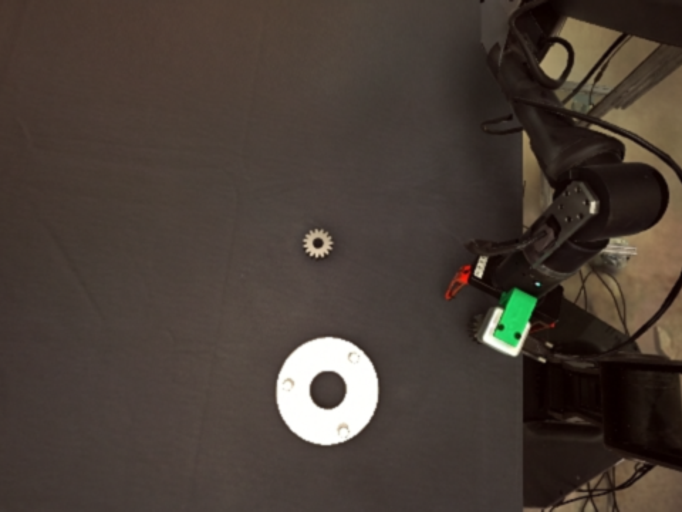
Q1. Estimate the camera's range to the silver carrier seen at (363, 390).
[a] 560 millimetres
[b] 359 millimetres
A1. a

Q2. Which sits closer to the camera, the spot at pixel (280, 319) or the spot at pixel (306, 7), in this frame?
[a] the spot at pixel (306, 7)
[b] the spot at pixel (280, 319)
A2. b

Q3. depth of the spot at pixel (351, 128)
[a] 398 millimetres
[b] 653 millimetres
A3. b

Q4. Which is farther out, the spot at pixel (223, 130) or the spot at pixel (513, 498)?
[a] the spot at pixel (223, 130)
[b] the spot at pixel (513, 498)
A4. a

Q5. Let me check the distance from the silver carrier seen at (363, 390) to the spot at pixel (374, 256).
[a] 374 millimetres
[b] 135 millimetres
[c] 190 millimetres
[d] 266 millimetres
A5. c

Q6. Camera distance of the spot at pixel (374, 256)?
[a] 293 millimetres
[b] 610 millimetres
A6. b

Q7. Depth of the spot at pixel (309, 428) from the viewer?
[a] 218 millimetres
[b] 546 millimetres
[c] 345 millimetres
A7. b

